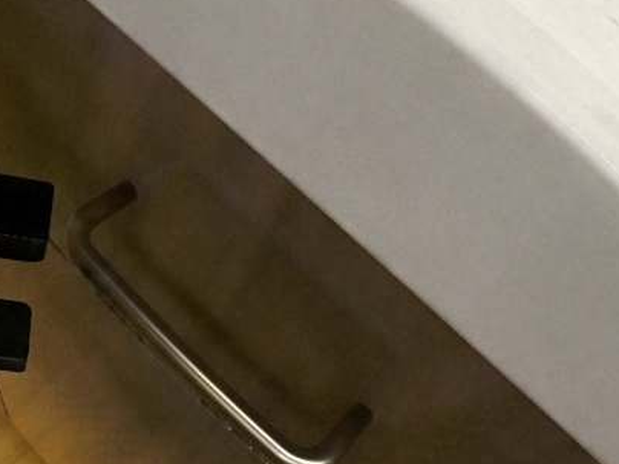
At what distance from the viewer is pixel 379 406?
0.160 meters

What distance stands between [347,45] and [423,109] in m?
0.013

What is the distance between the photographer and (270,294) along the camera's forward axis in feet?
0.536

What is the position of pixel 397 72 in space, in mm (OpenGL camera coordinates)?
(11, 20, -70)

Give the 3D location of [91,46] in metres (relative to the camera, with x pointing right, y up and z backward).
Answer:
(-0.065, 0.055, -0.158)

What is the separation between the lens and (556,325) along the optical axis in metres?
0.073

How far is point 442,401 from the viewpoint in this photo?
0.468ft

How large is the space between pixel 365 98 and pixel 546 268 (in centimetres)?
3.2

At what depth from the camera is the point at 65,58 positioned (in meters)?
0.170

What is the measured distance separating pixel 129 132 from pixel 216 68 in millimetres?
88

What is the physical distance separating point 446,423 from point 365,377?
2.6 cm

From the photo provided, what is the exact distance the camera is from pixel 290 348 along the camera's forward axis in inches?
6.74

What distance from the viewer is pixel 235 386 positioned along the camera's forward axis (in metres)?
0.206

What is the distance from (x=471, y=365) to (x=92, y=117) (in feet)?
0.444

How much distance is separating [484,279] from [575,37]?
0.131ft

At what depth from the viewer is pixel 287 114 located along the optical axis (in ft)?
0.277

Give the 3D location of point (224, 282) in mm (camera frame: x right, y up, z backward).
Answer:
(-26, -15, -175)

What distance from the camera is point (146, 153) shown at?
167 millimetres
